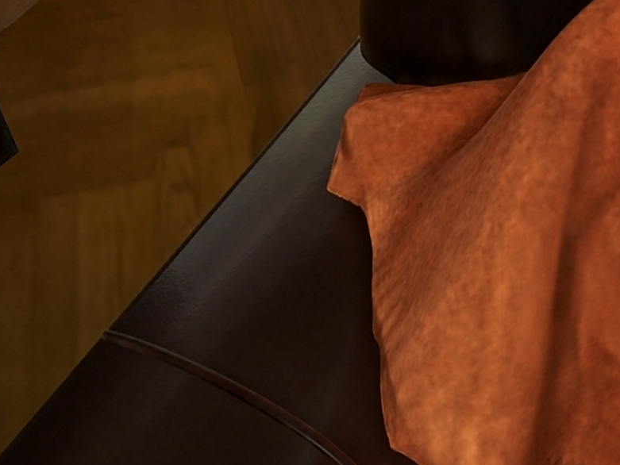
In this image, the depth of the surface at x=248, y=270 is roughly thirty-one centimetres.
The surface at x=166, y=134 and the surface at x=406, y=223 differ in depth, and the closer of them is the surface at x=406, y=223.
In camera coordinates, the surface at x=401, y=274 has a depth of twenty-seven centimetres.
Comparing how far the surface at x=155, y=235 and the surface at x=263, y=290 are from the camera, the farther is the surface at x=155, y=235.
